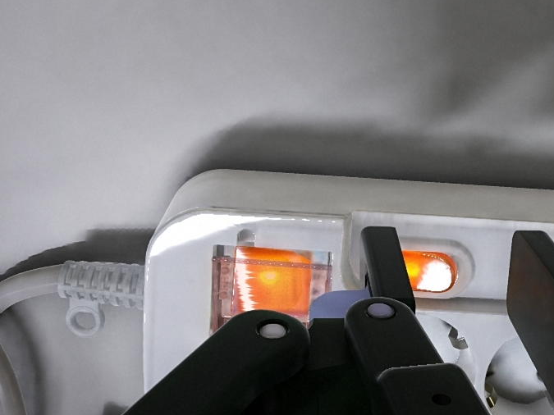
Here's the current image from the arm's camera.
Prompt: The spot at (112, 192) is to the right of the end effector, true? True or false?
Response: false

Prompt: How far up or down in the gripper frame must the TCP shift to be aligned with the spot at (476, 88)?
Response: 1.1 inches up

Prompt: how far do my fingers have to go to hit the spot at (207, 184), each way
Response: 2.4 inches to the left, 0.2 inches up, 1.8 inches forward

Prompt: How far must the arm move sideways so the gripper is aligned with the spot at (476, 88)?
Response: 0.8 inches to the right

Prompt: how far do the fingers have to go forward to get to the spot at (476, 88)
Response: 2.5 inches

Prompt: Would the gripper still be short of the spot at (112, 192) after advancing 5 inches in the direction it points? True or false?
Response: false

